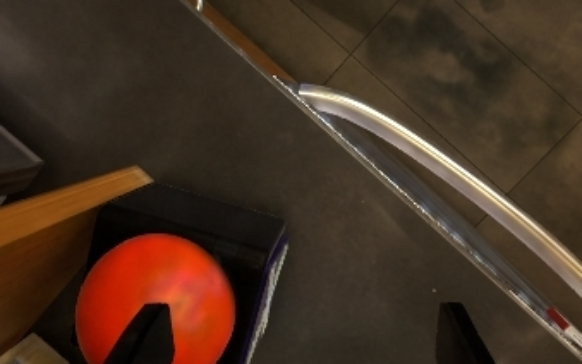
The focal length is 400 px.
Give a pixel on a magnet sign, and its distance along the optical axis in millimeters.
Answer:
[550,313], 372 millimeters

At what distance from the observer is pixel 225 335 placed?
23.5cm

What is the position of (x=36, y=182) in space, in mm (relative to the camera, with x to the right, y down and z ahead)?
(-201, -3, 336)

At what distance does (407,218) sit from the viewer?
29.9 centimetres

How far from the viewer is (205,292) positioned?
0.732ft

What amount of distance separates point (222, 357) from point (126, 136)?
17.7 cm

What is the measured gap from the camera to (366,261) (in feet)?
1.02

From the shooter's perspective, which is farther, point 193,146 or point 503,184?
point 503,184

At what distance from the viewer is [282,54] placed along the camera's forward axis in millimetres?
1113

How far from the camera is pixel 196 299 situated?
0.22 m

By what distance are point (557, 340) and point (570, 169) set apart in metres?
0.98

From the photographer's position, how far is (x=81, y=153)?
32.6 centimetres

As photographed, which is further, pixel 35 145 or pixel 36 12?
pixel 35 145

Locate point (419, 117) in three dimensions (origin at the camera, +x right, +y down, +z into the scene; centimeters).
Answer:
(37.4, -19.1, 109.4)

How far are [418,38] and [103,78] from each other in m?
0.95

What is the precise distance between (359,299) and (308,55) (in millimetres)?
910

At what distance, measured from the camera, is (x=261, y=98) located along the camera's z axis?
0.30m
